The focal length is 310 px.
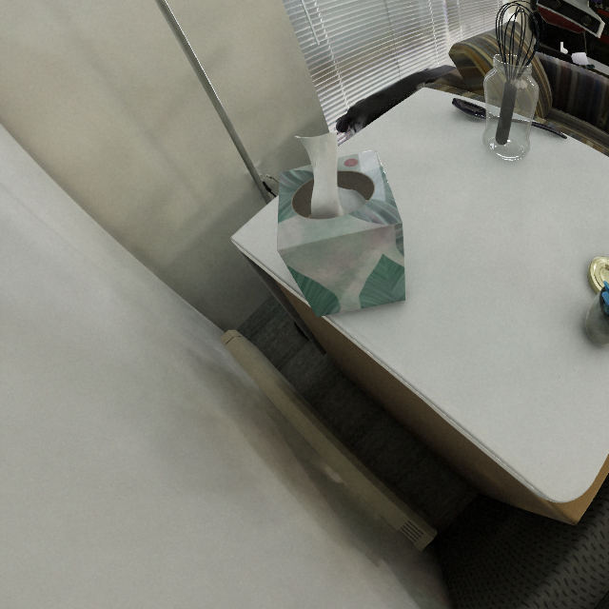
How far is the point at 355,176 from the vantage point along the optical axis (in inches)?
12.75

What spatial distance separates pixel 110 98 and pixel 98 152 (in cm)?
13.4

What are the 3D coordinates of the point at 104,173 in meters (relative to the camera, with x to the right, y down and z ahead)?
(-0.488, -0.318, 0.588)

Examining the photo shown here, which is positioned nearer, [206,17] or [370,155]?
[370,155]

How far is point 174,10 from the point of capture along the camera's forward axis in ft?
1.429

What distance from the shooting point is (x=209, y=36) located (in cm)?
53.4

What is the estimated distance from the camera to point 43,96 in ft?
1.230

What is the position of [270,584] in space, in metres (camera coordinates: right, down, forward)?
(-0.025, 0.209, 0.160)

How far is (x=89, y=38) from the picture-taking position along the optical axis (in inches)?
14.26

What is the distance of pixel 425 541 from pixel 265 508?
1.768 ft

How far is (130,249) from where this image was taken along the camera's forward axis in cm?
75.5

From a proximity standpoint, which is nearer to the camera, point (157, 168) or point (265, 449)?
point (265, 449)

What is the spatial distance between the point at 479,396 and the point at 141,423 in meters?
0.323

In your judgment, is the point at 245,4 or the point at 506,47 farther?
the point at 506,47

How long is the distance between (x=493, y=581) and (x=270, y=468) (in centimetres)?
39.4

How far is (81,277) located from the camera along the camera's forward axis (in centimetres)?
33.8

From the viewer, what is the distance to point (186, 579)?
0.116 m

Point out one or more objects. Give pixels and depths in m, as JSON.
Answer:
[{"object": "clear jar", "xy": [508, 94], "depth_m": 0.294}, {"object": "long thin metal pole", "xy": [166, 10], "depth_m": 0.268}, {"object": "black utensil", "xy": [465, 105], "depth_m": 0.476}]
